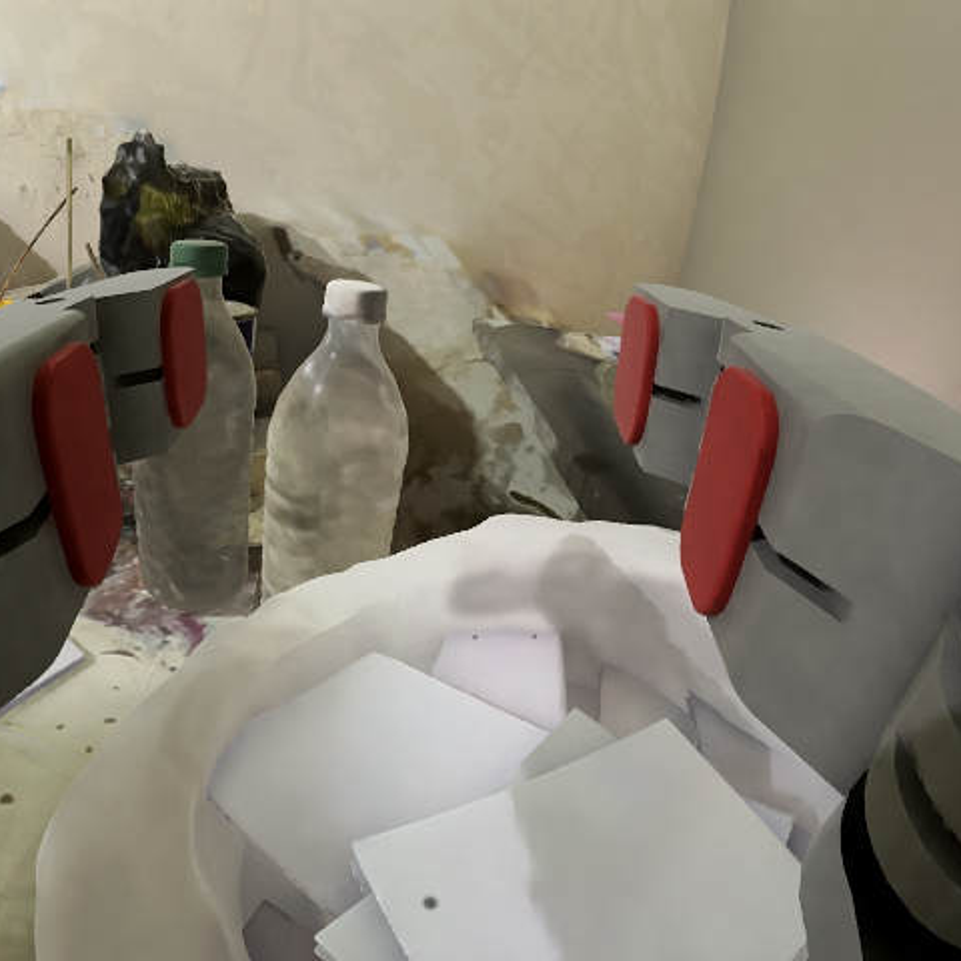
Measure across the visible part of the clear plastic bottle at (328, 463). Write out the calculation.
Actual span ~ 7.1 cm
Edges: (266, 460), (404, 468)
Span in the image = sqrt((404 - 266)**2 + (468 - 460)**2) = 138 px
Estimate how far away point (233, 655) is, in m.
0.213
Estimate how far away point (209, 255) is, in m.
0.269
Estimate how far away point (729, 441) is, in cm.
6.6
